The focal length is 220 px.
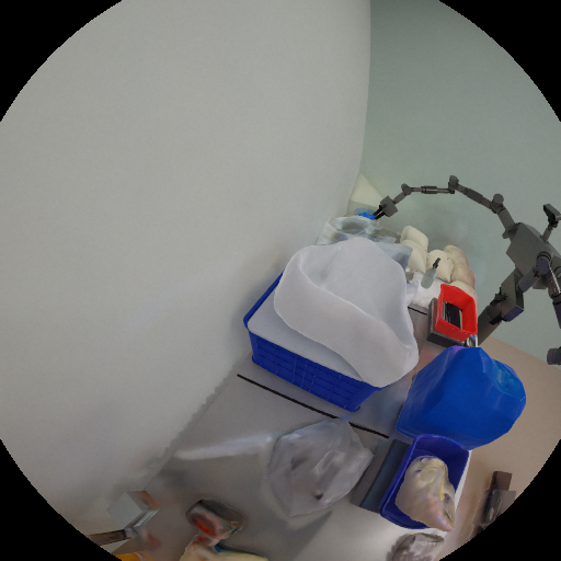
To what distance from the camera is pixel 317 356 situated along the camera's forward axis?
57.8 centimetres

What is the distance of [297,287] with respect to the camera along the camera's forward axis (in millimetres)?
481

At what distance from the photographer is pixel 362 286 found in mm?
691

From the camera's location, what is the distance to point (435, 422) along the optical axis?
448mm

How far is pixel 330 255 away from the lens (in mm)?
722

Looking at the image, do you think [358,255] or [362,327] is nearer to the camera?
[362,327]

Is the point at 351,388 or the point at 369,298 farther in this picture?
the point at 369,298

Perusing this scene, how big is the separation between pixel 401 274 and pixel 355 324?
0.321 m

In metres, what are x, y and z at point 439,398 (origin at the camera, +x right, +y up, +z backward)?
(0.443, -0.327, -0.442)

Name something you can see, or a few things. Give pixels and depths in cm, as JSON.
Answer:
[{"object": "crumpled clear plastic bag", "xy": [338, 454], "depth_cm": 53.7}, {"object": "small packet", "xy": [205, 516], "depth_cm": 35.4}, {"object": "red plastic tray", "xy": [464, 298], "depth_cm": 87.3}, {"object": "white liner bag", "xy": [318, 282], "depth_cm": 71.2}]

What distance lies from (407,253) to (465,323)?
19.60 inches

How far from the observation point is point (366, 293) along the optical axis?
2.203 ft

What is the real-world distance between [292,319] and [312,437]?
0.409 meters

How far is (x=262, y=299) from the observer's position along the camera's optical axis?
74.1cm

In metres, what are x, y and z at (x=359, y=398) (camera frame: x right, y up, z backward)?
(0.251, -0.373, -0.603)

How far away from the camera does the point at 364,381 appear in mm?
523

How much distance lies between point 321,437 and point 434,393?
370 mm
